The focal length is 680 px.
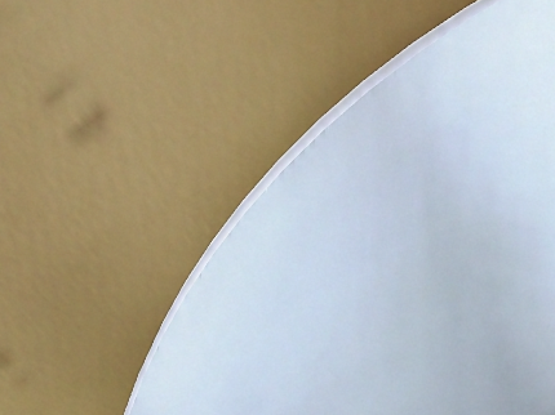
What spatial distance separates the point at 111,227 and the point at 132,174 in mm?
11

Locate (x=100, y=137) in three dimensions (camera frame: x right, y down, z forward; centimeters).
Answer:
(-3.1, -1.2, 12.5)

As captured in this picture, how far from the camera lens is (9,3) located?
0.119 meters

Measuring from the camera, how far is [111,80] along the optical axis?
0.400 ft

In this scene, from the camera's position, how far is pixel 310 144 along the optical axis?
0.248 ft

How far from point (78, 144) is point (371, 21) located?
0.055 meters

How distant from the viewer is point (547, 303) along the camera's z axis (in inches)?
3.12

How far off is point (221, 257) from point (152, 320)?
60 millimetres

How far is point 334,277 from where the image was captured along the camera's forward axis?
0.080 m

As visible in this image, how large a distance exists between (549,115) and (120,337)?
9.4cm

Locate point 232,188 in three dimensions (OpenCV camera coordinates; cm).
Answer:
(-0.8, -0.3, 12.6)

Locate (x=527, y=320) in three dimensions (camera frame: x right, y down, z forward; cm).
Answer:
(3.0, 1.4, 8.0)

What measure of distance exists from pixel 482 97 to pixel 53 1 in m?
0.077

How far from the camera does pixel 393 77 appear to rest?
0.240 feet

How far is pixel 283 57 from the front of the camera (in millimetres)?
119

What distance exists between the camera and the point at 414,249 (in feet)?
0.257

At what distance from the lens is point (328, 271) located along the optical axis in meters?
0.080

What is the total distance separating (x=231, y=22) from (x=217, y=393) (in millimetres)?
63
